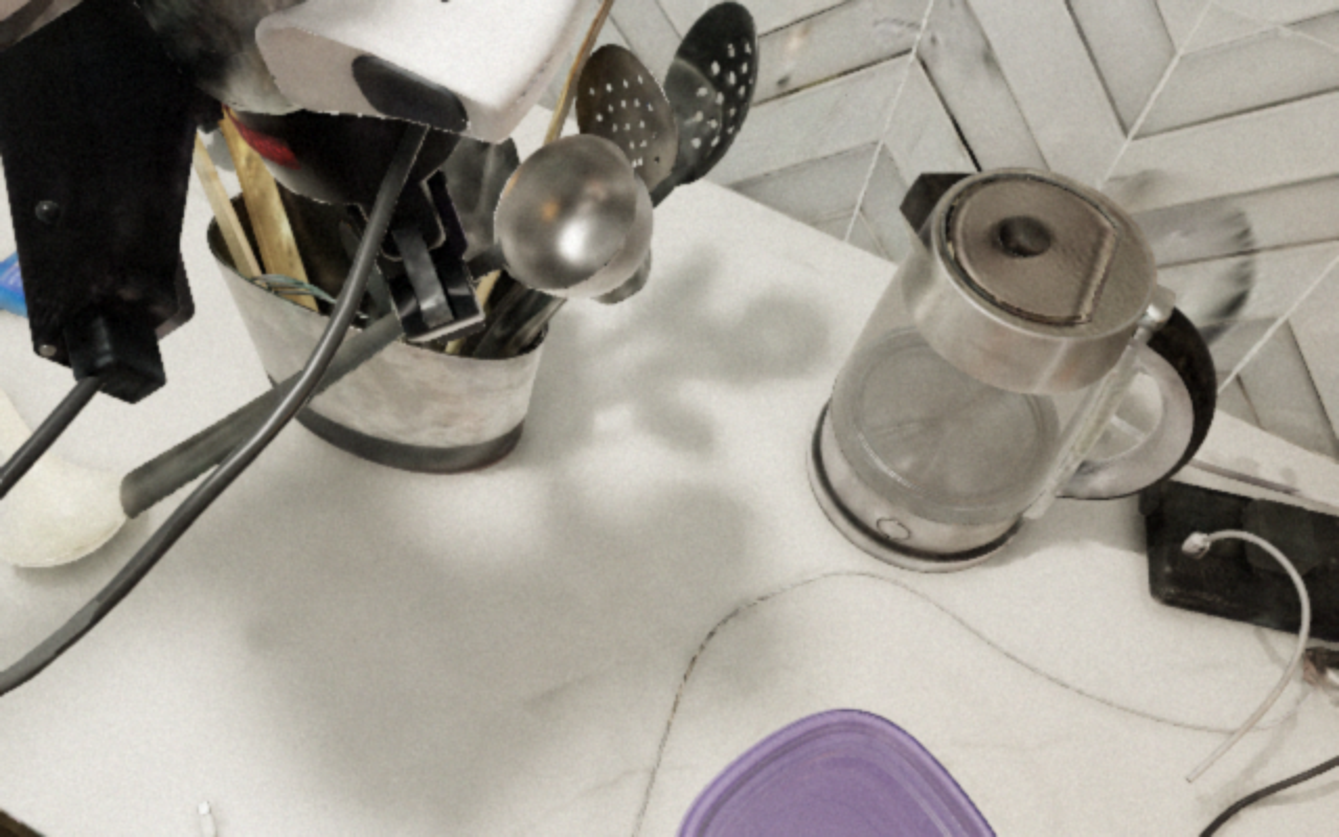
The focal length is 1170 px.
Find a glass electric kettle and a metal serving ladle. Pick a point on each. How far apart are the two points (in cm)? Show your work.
Glass electric kettle: at (992, 321), depth ~ 59.8 cm
Metal serving ladle: at (559, 247), depth ~ 52.2 cm
Gap across the image ~ 21.5 cm
Depth gap = 59.8 - 52.2 = 7.6 cm
Total distance = sqrt(gap across the image**2 + depth gap**2) = sqrt(21.5**2 + 7.6**2) = 22.8 cm
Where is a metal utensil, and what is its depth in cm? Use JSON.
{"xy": [553, 306], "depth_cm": 65.4}
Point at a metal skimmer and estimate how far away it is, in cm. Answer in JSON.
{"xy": [588, 105], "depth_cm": 63.2}
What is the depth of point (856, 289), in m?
0.909
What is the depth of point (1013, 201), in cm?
64.2
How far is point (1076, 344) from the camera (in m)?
0.596
